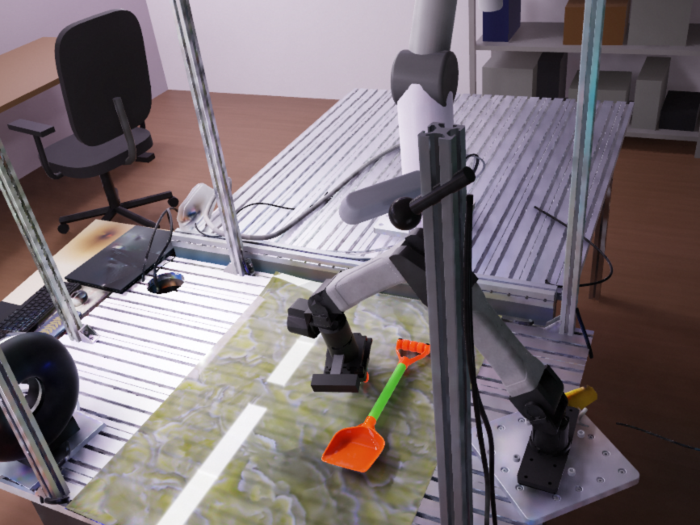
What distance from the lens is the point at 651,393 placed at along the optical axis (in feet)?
7.96

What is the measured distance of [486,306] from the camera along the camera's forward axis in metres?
1.20

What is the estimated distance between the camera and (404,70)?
5.565 feet

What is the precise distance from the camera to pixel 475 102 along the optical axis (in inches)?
102.98

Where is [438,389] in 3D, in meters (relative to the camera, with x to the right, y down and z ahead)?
(0.090, 0.130, 0.734)

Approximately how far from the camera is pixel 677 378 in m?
2.47

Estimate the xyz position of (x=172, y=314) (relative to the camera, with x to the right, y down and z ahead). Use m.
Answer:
(-0.446, 0.131, 1.798)

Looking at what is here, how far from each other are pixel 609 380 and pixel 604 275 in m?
0.65

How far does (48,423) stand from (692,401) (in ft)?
6.49

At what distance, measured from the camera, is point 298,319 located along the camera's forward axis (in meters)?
1.40

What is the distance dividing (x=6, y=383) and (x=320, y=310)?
21.58 inches

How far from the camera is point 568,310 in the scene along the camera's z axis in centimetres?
155.3

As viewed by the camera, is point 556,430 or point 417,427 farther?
point 417,427

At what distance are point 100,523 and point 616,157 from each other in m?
1.70

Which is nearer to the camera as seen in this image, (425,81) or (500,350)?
(500,350)

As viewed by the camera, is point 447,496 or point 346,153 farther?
point 346,153

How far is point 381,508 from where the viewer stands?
4.084 feet
